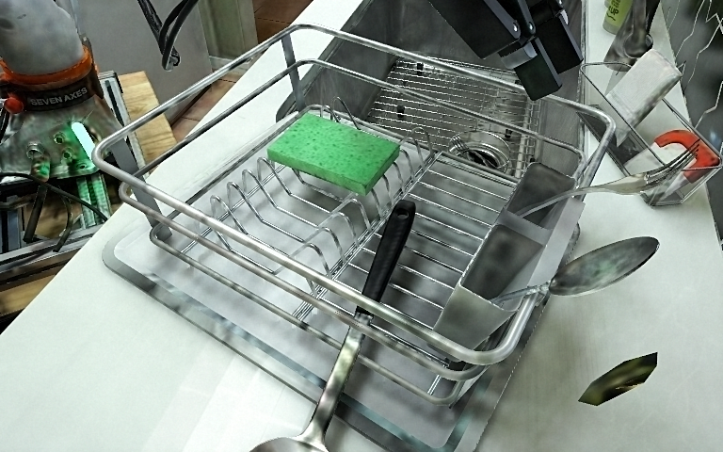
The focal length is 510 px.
Subtracting the depth of the spoon seen at (579, 273) from that of the black handled utensil seen at (317, 426) gives 2.4 inches.
Measured in 3D, the distance from the steel fork seen at (634, 182) to the green sponge seen at (361, 151) is 10.0 inches.
The estimated distance from the wire grid seen at (401, 110) to the black handled utensil seen at (317, 426) is 33.3 inches.
